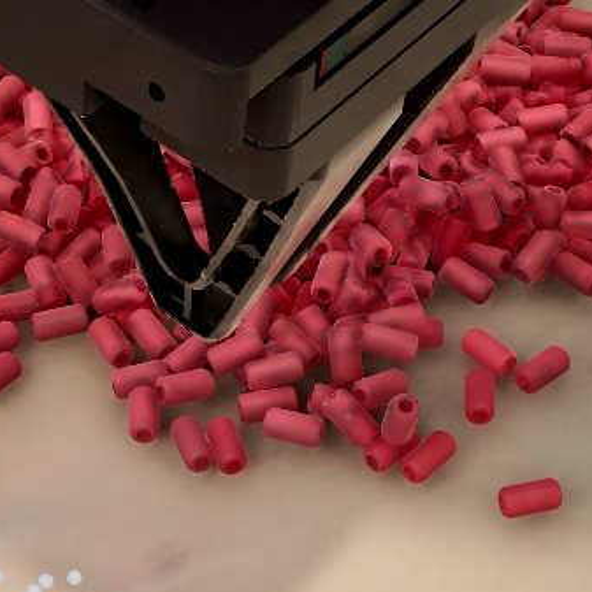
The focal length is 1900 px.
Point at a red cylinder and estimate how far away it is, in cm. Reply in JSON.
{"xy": [58, 220], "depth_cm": 37.6}
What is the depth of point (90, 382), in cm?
36.0
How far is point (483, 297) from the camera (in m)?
0.370
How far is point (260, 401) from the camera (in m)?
0.348
